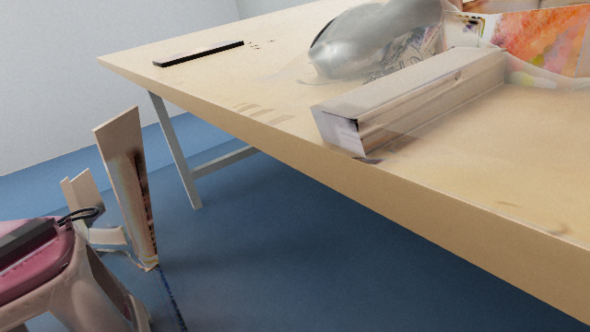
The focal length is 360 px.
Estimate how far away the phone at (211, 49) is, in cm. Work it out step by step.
True span ≈ 17.7 cm
Endpoints: (153, 65), (243, 41)
Span in the image = √((243 - 153)² + (65 - 41)²) = 93 px
Distance = focal length · true span / span in the image = 360 · 17.7 / 93 = 68.5 cm
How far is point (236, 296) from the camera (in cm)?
114.1
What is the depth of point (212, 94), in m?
0.361
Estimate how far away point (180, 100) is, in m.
0.434
